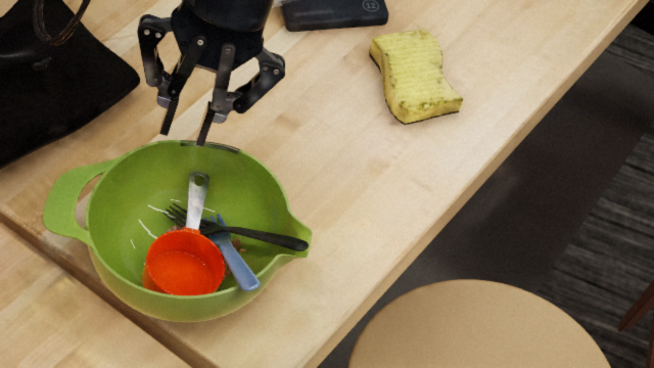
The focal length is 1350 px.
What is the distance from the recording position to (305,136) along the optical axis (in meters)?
1.429

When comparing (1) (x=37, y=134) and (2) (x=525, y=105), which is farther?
(2) (x=525, y=105)

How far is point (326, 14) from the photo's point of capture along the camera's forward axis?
1526 millimetres

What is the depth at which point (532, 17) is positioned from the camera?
5.171 feet

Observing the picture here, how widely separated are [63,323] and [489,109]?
1.717ft

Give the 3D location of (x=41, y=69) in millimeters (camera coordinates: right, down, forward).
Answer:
(-248, -100, 1168)

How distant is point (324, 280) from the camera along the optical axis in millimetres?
1313

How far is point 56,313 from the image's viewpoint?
1261 millimetres

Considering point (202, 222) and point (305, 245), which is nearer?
point (305, 245)

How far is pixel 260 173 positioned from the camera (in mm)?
1289

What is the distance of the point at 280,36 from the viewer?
152.0cm

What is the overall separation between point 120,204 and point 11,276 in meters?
0.123

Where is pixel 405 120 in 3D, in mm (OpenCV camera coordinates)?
(84, -68, 1442)

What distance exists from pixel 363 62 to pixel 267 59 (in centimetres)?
33.2

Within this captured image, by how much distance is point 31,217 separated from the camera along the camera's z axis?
1.330m

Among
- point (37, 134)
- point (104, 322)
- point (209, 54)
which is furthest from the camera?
point (37, 134)

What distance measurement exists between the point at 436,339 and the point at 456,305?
0.060 m
